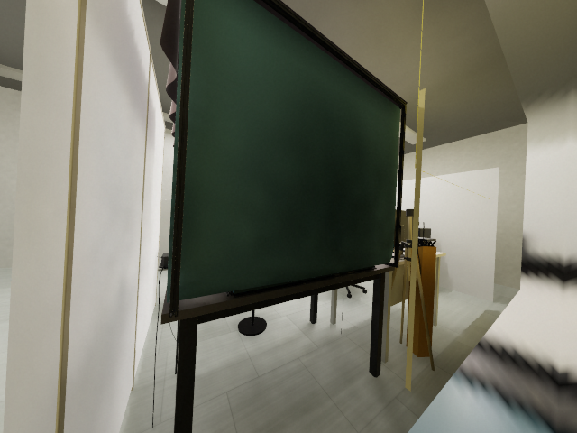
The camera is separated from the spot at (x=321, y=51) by 76.5 centimetres.
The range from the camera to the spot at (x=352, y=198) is 90.0 centimetres.
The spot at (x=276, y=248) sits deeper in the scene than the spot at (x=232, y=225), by 9.1 centimetres.
